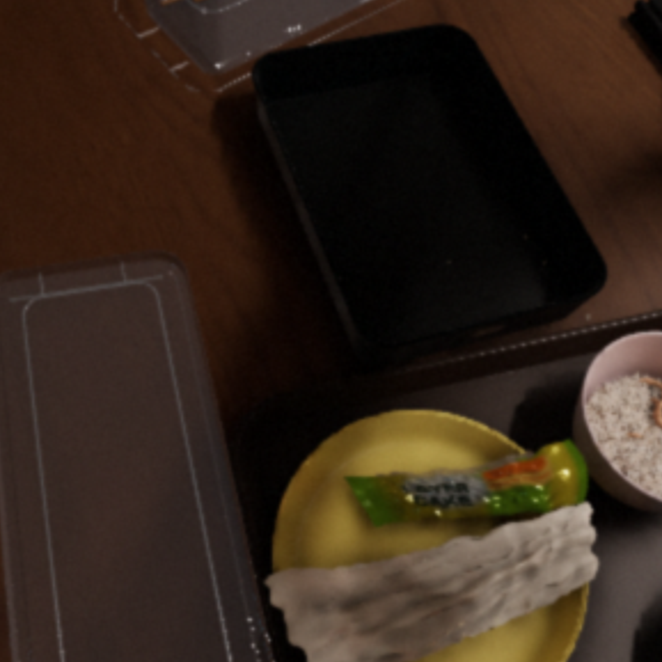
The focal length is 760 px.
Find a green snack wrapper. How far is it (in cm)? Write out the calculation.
Location: (530, 475)
Edge pixels: (364, 508), (586, 471)
Span in pixels = √((586 − 364)² + (508 − 471)²) = 225 px
Real span ≈ 13.4 cm
Distance = focal length × real span ÷ span in pixels = 760 × 13.4 ÷ 225 = 45.3 cm
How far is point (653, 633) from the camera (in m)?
0.456
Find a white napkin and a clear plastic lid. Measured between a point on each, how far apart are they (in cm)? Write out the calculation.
White napkin: at (383, 605), depth ≈ 42.1 cm
Clear plastic lid: at (104, 603), depth ≈ 44.1 cm
Gap in the image plane ≈ 15.9 cm
Depth gap = 44.1 − 42.1 = 2.0 cm
Total distance = √(gap in the image plane² + depth gap²) = √(15.9² + 2.0²) = 16.0 cm
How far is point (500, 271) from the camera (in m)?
0.564
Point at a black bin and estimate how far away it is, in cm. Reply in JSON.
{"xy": [390, 170], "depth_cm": 59.7}
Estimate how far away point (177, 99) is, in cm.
61.6
